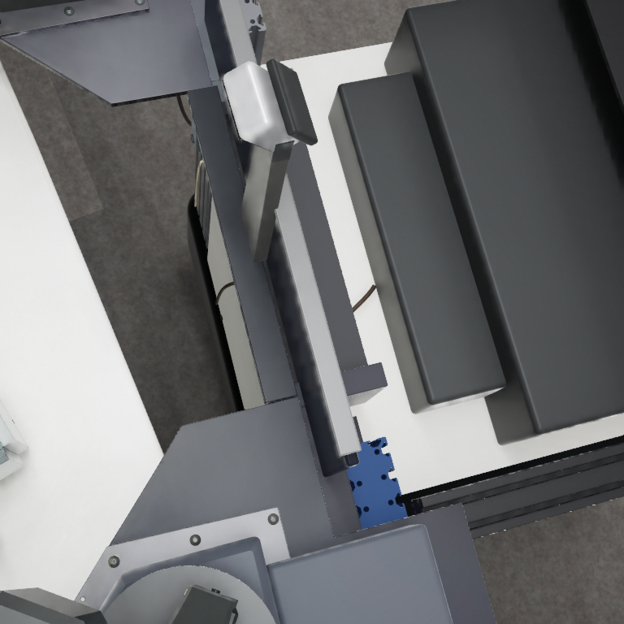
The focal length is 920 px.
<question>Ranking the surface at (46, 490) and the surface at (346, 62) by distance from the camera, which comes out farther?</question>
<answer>the surface at (346, 62)</answer>
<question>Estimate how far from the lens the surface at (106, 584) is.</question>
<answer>approximately 662mm</answer>
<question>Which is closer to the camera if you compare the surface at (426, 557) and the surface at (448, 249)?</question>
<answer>the surface at (426, 557)</answer>
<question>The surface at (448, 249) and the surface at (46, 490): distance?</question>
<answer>approximately 418mm</answer>
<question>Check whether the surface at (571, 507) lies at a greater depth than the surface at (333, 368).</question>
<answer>yes</answer>
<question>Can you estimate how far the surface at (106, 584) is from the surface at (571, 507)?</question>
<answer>approximately 359mm</answer>
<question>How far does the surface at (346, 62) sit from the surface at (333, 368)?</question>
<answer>approximately 473mm</answer>
